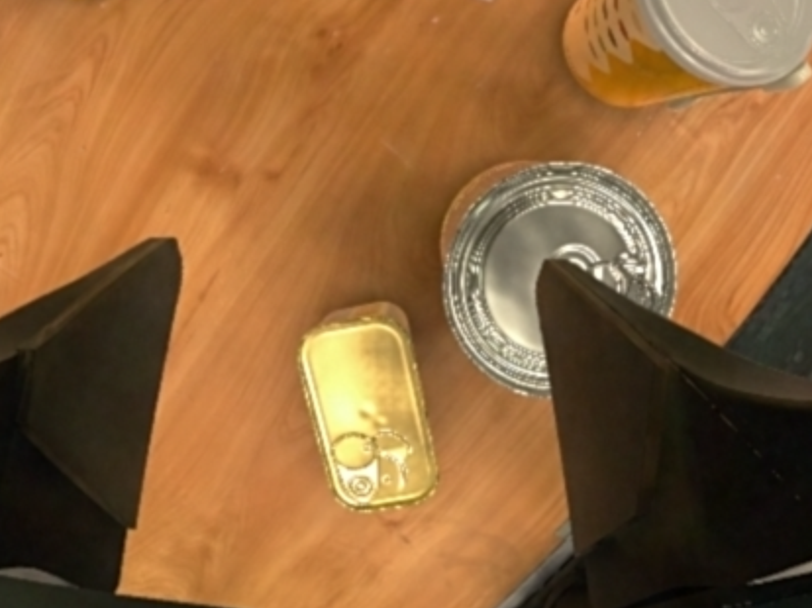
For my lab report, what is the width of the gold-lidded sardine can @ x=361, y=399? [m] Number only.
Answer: 0.054
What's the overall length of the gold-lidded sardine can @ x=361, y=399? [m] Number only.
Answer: 0.103
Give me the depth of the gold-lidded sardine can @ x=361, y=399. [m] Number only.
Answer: 0.313
